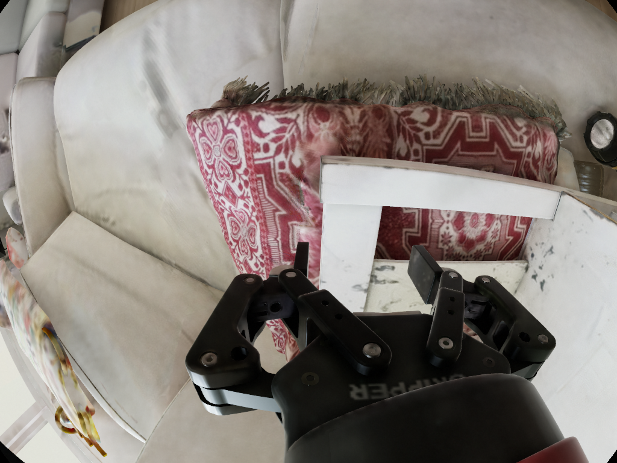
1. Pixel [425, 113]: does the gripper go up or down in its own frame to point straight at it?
up
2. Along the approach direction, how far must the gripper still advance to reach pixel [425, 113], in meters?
0.076 meters
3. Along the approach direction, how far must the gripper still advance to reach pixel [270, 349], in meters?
0.184 meters
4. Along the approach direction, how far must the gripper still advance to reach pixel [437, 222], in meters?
0.070 meters
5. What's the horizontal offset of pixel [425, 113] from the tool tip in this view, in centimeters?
right by 7.1 centimeters
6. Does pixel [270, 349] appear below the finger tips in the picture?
yes
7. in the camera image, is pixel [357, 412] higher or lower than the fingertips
lower
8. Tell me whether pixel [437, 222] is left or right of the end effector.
right
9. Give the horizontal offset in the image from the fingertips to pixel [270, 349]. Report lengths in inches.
left by 4.3 inches
